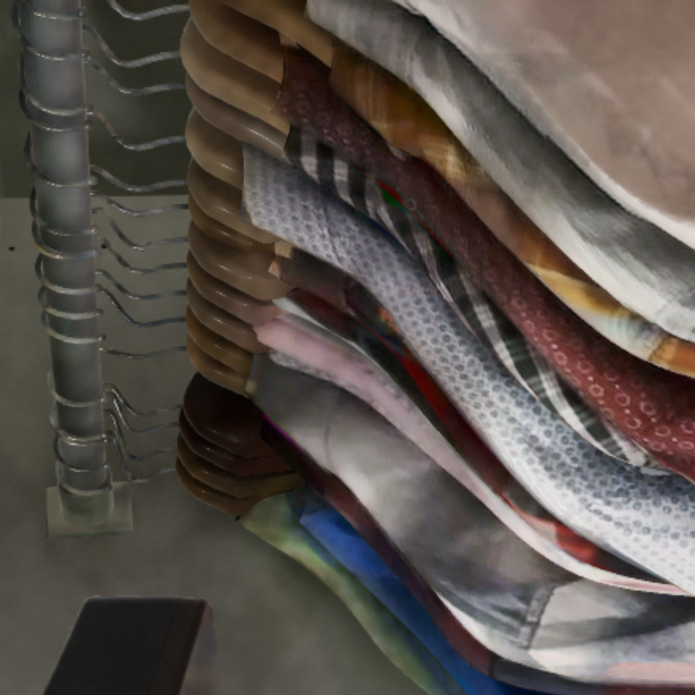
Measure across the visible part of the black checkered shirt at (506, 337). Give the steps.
Actual span ≈ 20.4 cm
Opposite edges: (289, 131), (644, 467)
Span in the image = √((644 - 289)² + (467 - 131)²) = 489 px
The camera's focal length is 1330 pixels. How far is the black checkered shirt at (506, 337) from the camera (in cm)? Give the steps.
Distance from the camera = focal length · actual span / span in the image = 1330 · 20.4 / 489 = 55.5 cm
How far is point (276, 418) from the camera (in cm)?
70.7
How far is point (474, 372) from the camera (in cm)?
55.6
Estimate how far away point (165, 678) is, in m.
0.066
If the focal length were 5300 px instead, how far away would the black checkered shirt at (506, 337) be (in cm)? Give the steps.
Distance from the camera = focal length · actual span / span in the image = 5300 · 20.4 / 489 = 221.1 cm
